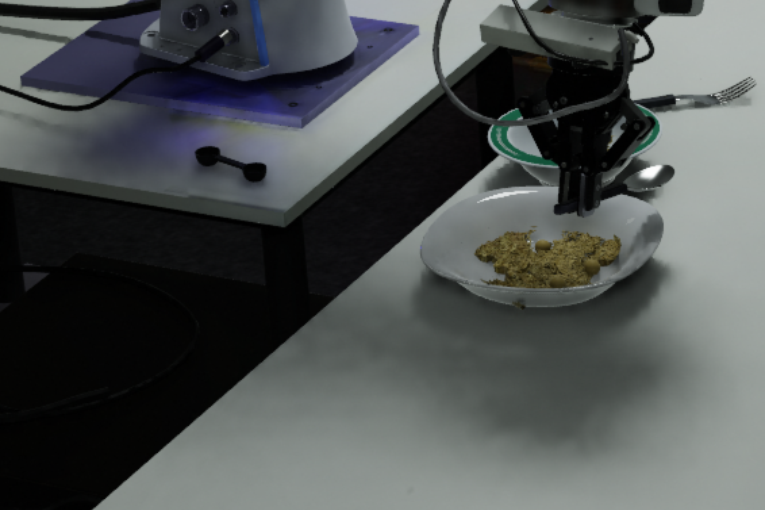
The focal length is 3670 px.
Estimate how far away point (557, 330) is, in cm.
323.5
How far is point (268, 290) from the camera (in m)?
3.555
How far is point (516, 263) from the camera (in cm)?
333.3
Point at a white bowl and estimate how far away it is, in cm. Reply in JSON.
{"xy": [481, 211], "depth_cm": 338.8}
